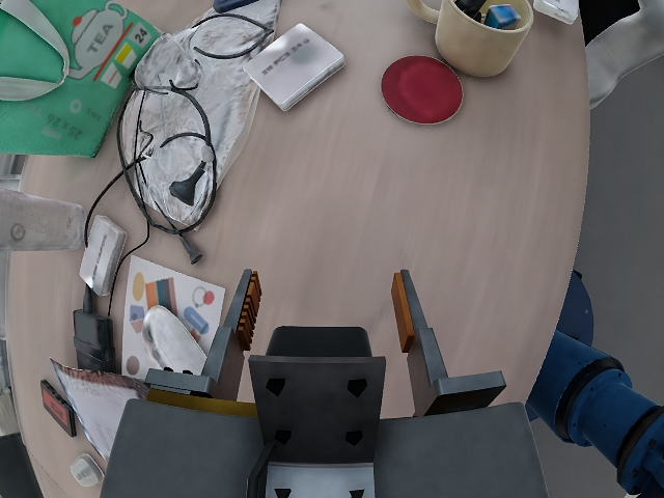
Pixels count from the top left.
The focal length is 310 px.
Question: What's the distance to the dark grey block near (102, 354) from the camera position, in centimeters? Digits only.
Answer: 32.6

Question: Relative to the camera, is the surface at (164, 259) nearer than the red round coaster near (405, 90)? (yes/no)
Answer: no

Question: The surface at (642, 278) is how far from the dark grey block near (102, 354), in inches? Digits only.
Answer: 69.1

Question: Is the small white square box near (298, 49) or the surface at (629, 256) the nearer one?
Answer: small white square box near (298, 49)

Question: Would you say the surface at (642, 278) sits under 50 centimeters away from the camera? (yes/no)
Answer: no

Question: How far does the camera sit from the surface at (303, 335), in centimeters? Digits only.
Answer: 6.9

